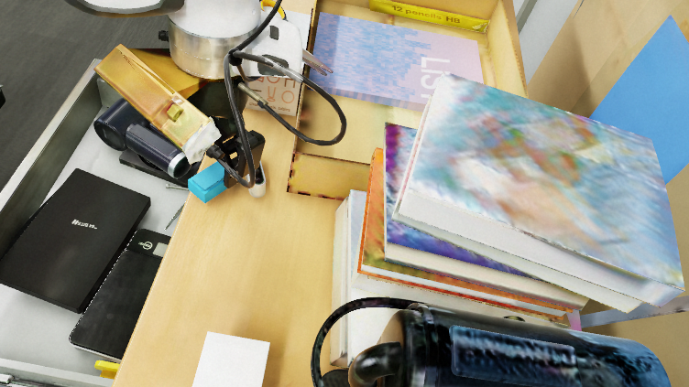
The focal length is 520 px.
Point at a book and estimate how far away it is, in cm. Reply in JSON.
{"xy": [480, 180], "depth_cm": 43.8}
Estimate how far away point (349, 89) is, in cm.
82.9
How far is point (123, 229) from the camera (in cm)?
76.3
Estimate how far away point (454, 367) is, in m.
0.343
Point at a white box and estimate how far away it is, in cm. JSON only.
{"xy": [222, 360], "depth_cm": 42.4}
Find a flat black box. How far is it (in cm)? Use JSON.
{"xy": [60, 232], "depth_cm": 73.5}
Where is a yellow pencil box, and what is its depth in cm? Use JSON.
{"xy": [413, 13], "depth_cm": 100.0}
